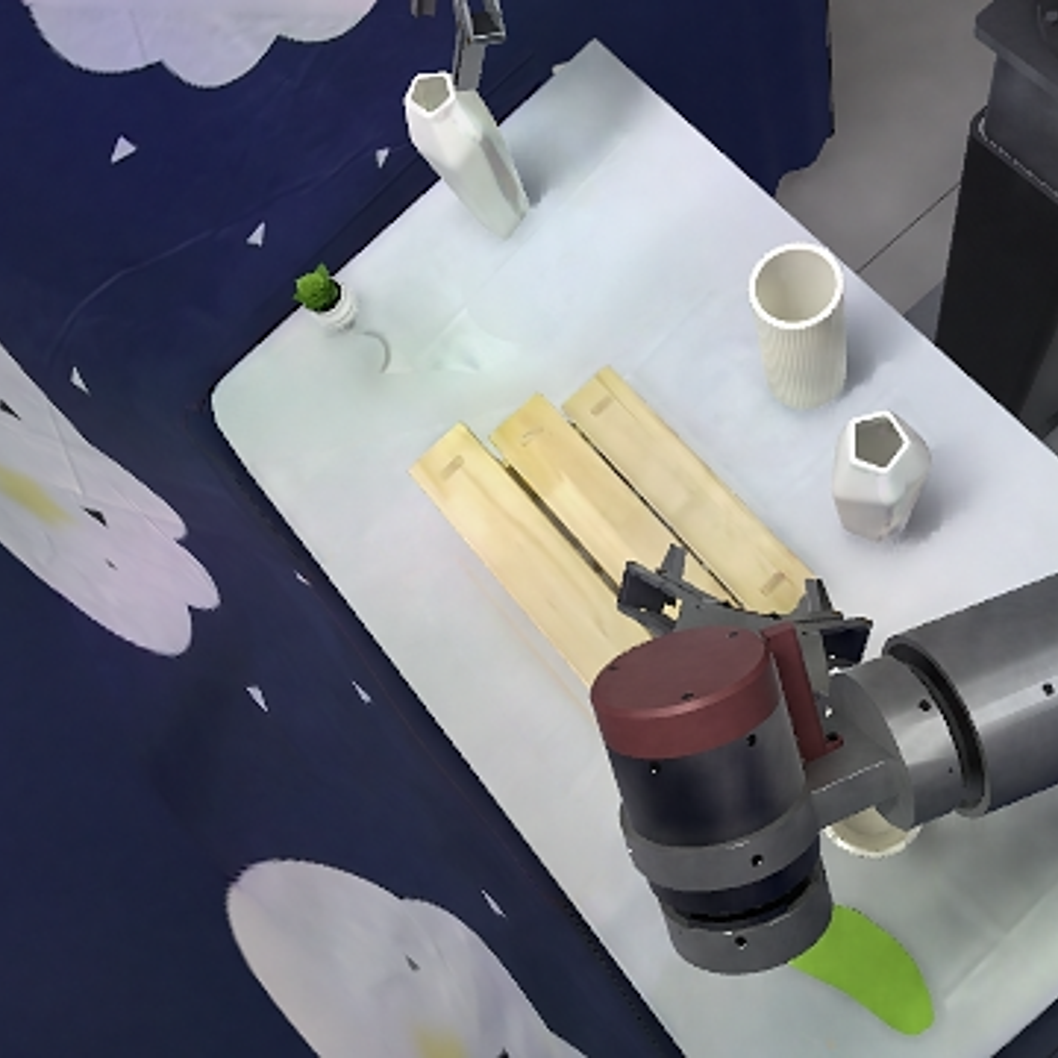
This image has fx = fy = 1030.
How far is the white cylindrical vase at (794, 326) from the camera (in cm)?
89.4
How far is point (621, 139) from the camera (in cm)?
114.6
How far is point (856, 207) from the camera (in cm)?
185.3
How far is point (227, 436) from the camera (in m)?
1.183
